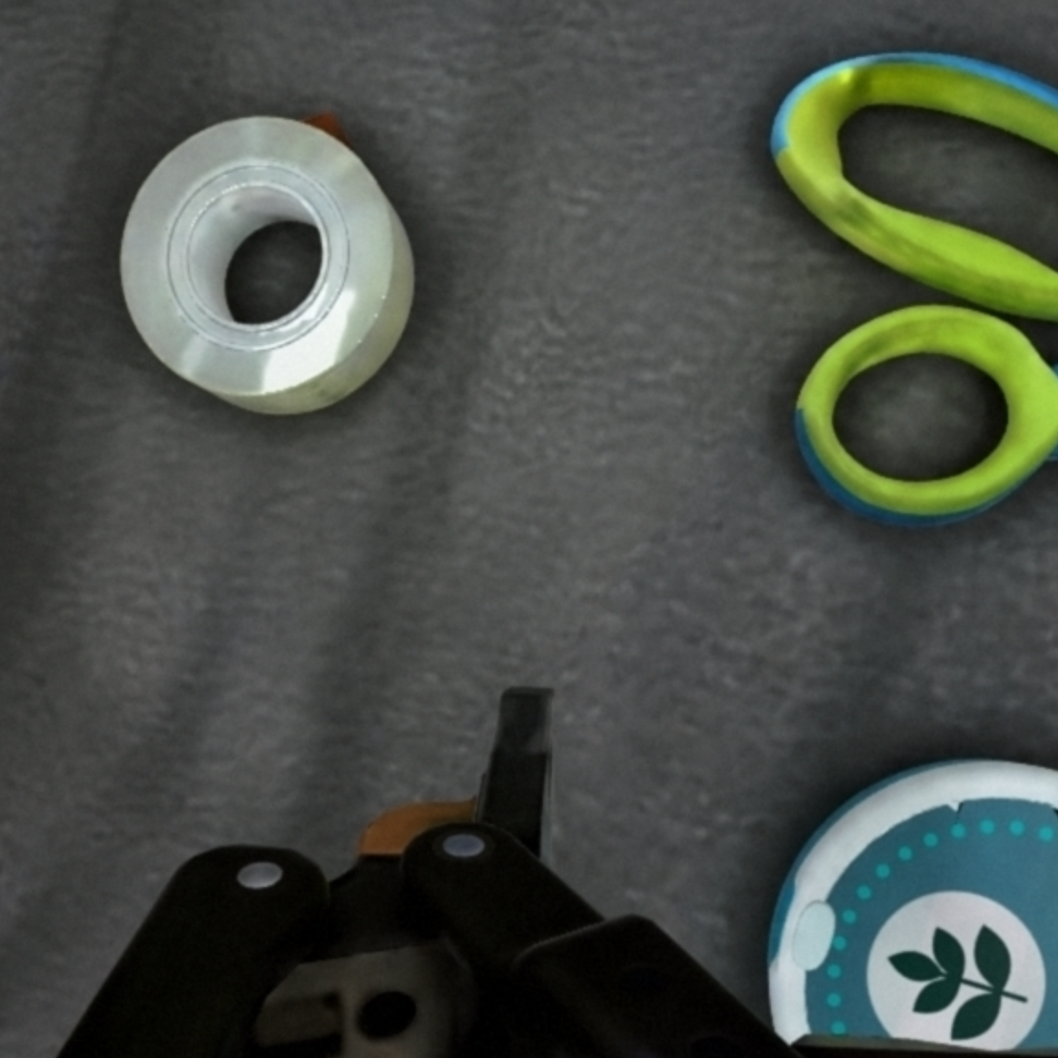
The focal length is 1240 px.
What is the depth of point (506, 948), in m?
0.102
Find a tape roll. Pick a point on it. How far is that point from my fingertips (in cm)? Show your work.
Where the fingertips would meet: pixel (824, 737), depth ≈ 17.0 cm
Tape roll: pixel (276, 356), depth ≈ 23.1 cm
Ahead = object depth − fingertip depth = 23.1 − 17.0 = 6.1 cm
Right of the fingertips ≈ -8.8 cm
Down from the fingertips ≈ -6.4 cm
Straight-line distance = √(ahead² + right² + down²) = √(6.1² + (-8.8)² + (-6.4)²) = 12.5 cm
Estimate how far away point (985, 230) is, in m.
0.234
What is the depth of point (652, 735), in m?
0.241
